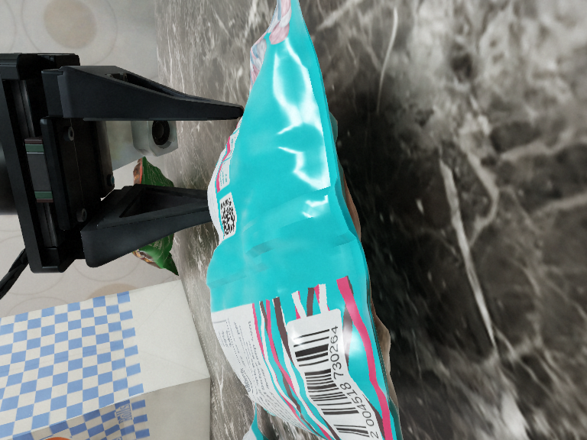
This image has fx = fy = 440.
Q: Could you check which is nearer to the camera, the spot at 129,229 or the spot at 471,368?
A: the spot at 471,368
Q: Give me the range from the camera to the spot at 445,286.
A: approx. 4.4 in
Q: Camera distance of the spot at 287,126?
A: approx. 4.1 in
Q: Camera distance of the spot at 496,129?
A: approx. 3.6 in
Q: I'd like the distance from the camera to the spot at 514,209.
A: approx. 3.5 in
